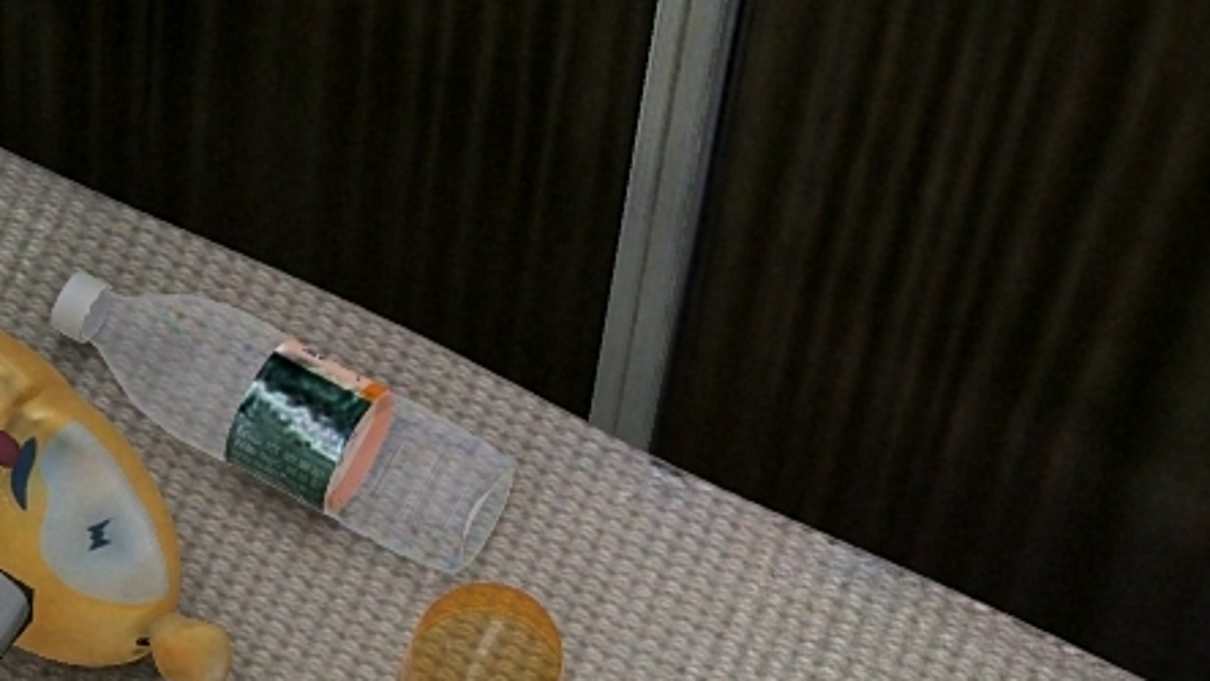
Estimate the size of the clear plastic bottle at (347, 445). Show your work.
Actual size ≈ 20.9 cm
Edge pixels: (89, 311), (495, 523)
Size in the image = √((495 - 89)² + (523 - 311)²) = 458 px
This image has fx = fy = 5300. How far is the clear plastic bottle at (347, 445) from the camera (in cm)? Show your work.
Depth = focal length × actual size / size in the image = 5300 × 20.9 / 458 = 241.9 cm
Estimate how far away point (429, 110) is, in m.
2.558
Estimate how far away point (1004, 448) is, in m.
2.599
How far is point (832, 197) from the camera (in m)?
2.483
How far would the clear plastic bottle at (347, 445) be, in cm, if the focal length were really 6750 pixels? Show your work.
Depth = focal length × actual size / size in the image = 6750 × 20.9 / 458 = 308.0 cm
